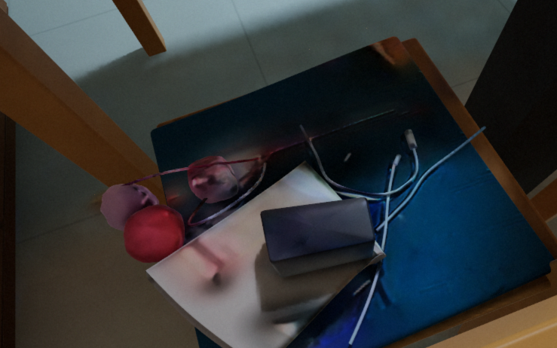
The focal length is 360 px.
<question>100 centimeters — is the surface at [151, 280] closer than that to the camera? (Y/N)</question>
<answer>Y</answer>
<question>Depth estimate for the surface at [262, 253], please. In centimeters, please.</question>
<answer>39.5</answer>
<question>Give me the range from the camera to the flat white slab at [201, 285]. In centimeters, please.</question>
<answer>39.0</answer>
<question>Tell me the distance from the camera to the dark box at [295, 232]. In centimeters, please.</question>
<answer>34.1</answer>
<question>How long would a straight line from the flat white slab at [201, 285] to the dark box at [295, 232] be (centimeters)?</question>
<answer>12.6</answer>
